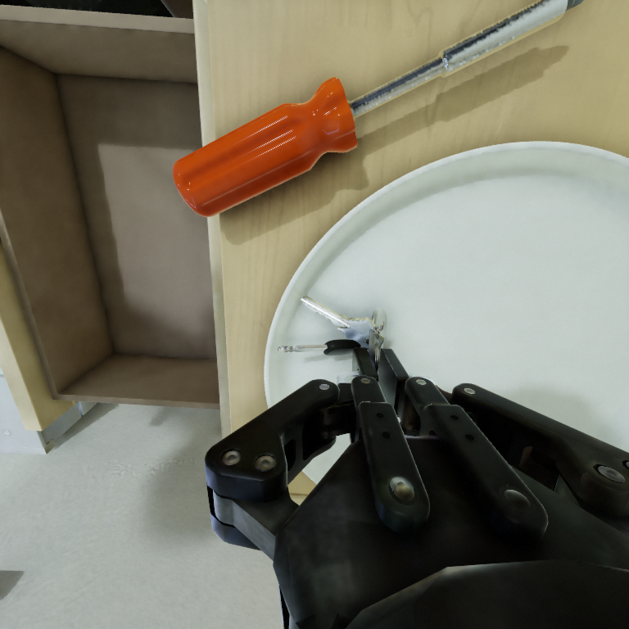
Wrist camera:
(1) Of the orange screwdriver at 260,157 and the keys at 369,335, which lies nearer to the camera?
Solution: the orange screwdriver
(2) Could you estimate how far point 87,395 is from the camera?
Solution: 31.1 centimeters
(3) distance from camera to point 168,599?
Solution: 26.7 centimeters
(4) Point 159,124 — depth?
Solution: 29.7 centimeters
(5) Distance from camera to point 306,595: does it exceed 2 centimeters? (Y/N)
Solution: Y
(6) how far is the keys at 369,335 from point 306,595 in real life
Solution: 11.5 centimeters
